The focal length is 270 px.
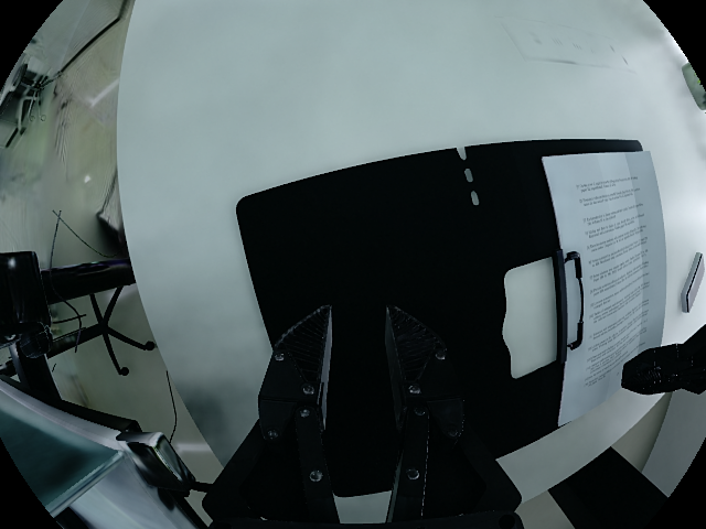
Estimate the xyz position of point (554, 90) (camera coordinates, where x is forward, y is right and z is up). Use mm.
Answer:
(190, 216, 186)

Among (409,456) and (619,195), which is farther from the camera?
(619,195)

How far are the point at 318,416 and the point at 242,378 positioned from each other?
0.153m

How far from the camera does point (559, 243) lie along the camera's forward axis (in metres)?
0.200

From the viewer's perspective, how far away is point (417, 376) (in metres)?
0.104

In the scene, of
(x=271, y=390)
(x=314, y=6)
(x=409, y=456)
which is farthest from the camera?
(x=314, y=6)

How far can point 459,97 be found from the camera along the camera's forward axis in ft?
0.637

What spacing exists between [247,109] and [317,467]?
0.818ft

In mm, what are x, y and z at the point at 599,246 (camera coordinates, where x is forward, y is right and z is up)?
(191, 246, 18)

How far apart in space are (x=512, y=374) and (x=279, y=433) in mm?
228

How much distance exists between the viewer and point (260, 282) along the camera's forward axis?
0.205 meters

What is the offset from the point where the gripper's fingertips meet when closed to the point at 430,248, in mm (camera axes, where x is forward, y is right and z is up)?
(40, 56, 47)

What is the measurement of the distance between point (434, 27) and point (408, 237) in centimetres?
22.0

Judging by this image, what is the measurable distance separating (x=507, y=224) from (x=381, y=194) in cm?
11.0

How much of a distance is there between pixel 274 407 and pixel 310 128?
0.196m

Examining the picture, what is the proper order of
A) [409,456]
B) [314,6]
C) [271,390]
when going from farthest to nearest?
[314,6]
[271,390]
[409,456]

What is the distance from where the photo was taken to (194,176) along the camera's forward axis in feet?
0.660

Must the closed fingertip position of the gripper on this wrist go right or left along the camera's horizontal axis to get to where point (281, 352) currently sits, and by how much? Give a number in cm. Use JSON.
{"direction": "left", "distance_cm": 3.6}

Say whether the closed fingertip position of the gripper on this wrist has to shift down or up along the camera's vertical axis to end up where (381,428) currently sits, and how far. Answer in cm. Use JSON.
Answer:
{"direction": "down", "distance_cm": 11.5}

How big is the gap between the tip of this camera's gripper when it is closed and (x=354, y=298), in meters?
0.044

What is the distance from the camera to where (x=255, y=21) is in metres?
0.187

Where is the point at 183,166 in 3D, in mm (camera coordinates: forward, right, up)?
(200, -153, 88)

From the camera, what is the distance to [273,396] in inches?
3.69

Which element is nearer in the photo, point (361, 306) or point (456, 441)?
point (456, 441)

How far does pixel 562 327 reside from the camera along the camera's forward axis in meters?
0.200

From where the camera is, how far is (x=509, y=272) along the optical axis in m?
0.206

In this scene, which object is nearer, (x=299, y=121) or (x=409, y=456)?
(x=409, y=456)
